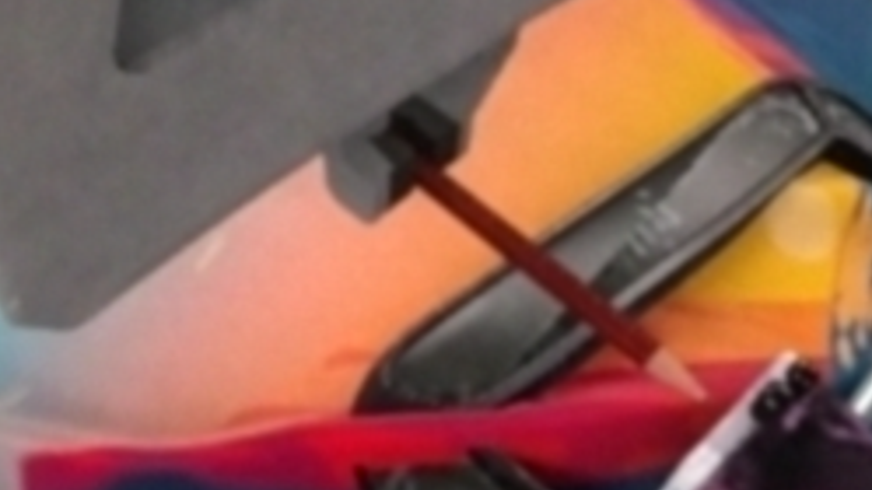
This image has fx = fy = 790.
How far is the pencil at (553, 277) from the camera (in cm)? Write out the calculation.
True size ≈ 9.0 cm
Opposite edges: (417, 168), (717, 408)
Apparent size = √((717 − 417)² + (408 − 168)²) = 384 px
Distance from the camera = focal length × true size ÷ apparent size = 790 × 9.0 ÷ 384 = 18.5 cm
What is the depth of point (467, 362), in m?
0.240
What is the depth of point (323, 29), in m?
0.113
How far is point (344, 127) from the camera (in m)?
0.134
